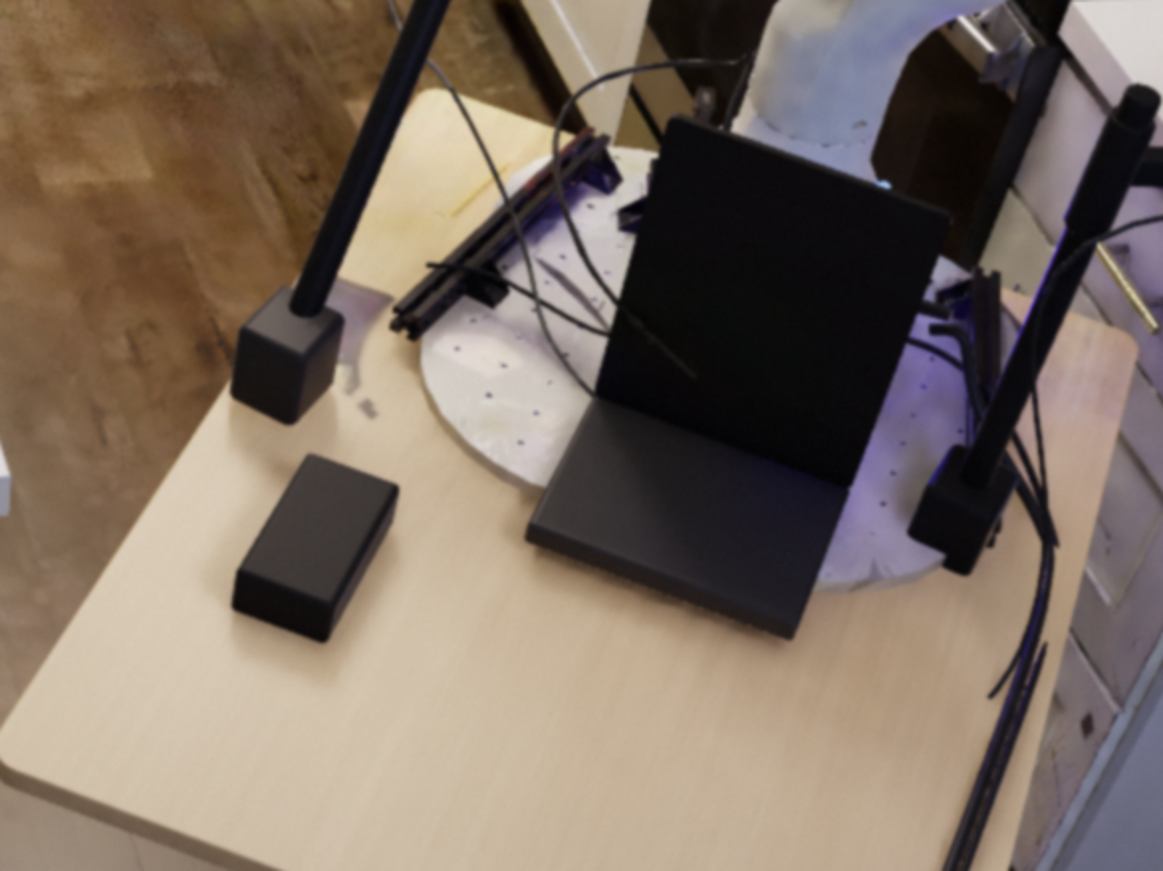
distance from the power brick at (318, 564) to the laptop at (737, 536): 0.3 metres.
